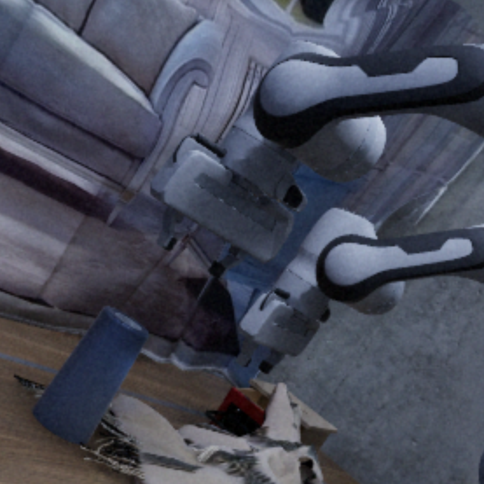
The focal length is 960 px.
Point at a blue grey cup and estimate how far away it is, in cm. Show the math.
Pixel: (79, 418)
Edges: (54, 433), (134, 319)
Apparent span = sqrt((134 - 54)^2 + (433 - 319)^2) = 139 px
True span: about 18.3 cm
Distance = focal length * true span / apparent span = 960 * 18.3 / 139 = 126.4 cm
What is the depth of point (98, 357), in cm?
123.9
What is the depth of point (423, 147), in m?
2.085
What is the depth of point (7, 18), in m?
1.394
